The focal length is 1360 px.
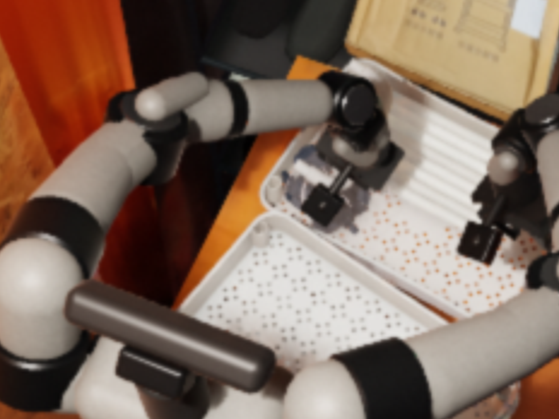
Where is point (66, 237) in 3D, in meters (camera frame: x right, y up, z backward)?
(-0.188, -0.025, -1.204)

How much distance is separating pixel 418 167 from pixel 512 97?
16.2cm

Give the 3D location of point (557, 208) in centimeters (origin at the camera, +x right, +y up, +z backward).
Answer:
(27.5, 0.1, -134.5)

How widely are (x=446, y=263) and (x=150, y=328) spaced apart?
833mm

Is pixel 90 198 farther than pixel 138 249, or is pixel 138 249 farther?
pixel 138 249

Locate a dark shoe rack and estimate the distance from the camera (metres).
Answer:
[268,56], 2.078 metres

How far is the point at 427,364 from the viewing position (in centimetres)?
113.8

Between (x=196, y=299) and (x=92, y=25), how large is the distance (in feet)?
1.407

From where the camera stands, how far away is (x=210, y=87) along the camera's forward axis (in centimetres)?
147.1

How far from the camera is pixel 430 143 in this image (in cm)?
193.0

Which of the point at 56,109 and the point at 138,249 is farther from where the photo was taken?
the point at 138,249

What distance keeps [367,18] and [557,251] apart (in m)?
0.758

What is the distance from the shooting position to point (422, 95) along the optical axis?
1.947 m

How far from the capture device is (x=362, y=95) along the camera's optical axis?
62.00 inches

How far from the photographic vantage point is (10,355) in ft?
4.044

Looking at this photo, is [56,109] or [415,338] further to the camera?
[56,109]

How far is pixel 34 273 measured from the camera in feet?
3.843

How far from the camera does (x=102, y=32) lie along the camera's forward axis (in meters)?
1.520
